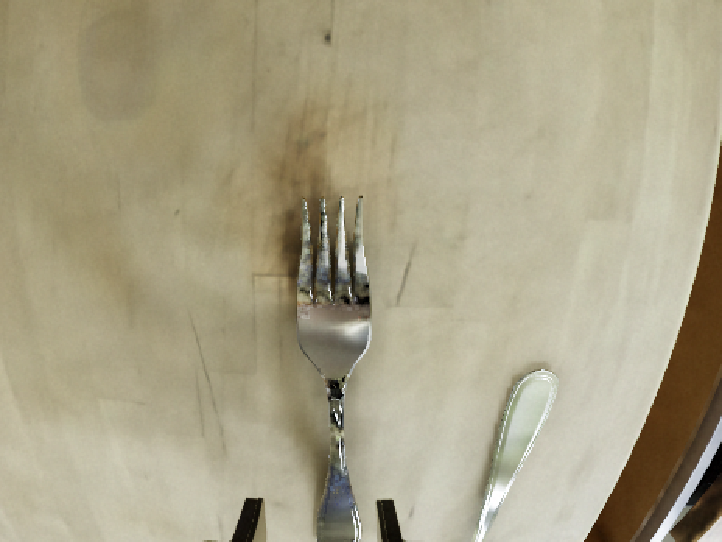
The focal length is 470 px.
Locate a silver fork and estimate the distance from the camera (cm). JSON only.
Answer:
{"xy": [347, 321], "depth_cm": 16.3}

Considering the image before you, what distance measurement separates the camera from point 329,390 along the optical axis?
16.3 cm

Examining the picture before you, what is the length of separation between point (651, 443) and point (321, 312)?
1.118 ft

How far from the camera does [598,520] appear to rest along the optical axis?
39.3 centimetres

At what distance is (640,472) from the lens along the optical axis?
343 mm

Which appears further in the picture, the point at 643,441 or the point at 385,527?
the point at 643,441

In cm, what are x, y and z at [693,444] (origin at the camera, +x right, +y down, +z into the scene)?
(25.6, 14.3, 29.0)

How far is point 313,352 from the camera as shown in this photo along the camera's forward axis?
0.537ft

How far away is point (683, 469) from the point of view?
29.5cm

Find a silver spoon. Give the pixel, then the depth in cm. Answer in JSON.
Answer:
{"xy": [539, 397], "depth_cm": 18.3}

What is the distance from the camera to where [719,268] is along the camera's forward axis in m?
0.270

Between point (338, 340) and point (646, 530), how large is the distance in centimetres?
37.0

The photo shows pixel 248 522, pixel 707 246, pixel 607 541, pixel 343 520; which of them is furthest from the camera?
pixel 607 541

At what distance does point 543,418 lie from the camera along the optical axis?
0.189 meters

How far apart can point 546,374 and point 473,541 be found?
10.0 cm

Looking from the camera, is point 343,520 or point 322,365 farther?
point 343,520

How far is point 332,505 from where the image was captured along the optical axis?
19.5 cm

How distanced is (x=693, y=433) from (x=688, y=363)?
0.055 m

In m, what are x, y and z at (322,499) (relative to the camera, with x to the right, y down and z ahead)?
(-0.015, 0.101, 0.192)
